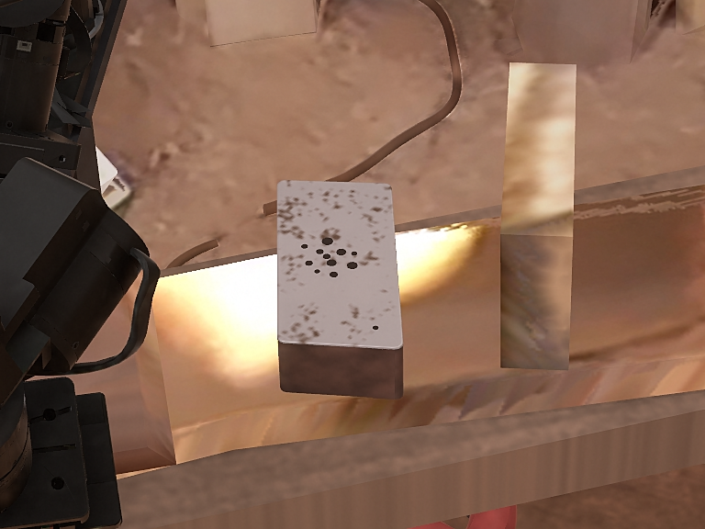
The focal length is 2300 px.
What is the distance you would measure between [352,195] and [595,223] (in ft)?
0.448

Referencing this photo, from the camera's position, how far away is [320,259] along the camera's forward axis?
3.825 ft

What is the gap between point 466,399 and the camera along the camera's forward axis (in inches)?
45.33

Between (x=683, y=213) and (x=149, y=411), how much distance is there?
321mm

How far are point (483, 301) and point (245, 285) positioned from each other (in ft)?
0.410

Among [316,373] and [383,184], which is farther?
[383,184]

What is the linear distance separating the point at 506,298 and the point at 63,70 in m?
0.250

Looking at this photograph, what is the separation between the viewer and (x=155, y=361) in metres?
1.158

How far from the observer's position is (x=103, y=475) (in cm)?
102.3

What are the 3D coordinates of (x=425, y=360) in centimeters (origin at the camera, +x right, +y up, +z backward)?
(3.7, -4.9, -116.1)

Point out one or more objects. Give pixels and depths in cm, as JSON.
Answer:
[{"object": "small wooden offcut block", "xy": [542, 173], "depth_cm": 111.8}, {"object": "white speckled block", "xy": [344, 297], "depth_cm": 114.5}]

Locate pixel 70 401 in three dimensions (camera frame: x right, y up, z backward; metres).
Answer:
(-0.124, -0.060, -1.009)

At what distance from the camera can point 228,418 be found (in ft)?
3.722

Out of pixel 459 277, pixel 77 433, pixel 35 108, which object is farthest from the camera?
pixel 459 277

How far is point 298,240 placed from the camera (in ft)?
3.861

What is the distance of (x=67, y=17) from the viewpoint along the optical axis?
1146 mm

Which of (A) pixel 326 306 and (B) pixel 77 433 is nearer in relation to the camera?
(B) pixel 77 433

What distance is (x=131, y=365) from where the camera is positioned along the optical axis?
44.57 inches
